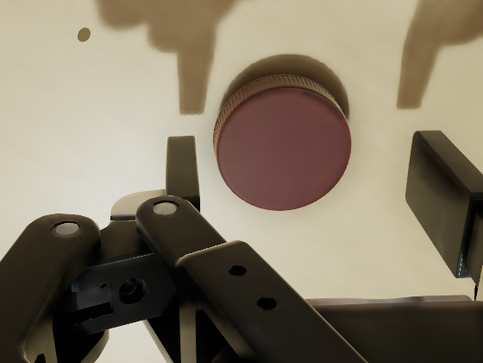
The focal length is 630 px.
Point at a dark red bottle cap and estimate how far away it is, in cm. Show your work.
Pixel: (302, 143)
Edges: (220, 173), (342, 112)
Size in pixels = √((342 − 220)² + (173 − 112)²) = 136 px
Physical size ≈ 3.9 cm
Depth = focal length × physical size ÷ size in pixels = 630 × 3.9 ÷ 136 = 18.1 cm
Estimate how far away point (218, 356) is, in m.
0.092
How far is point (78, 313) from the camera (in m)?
0.122
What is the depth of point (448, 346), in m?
0.092
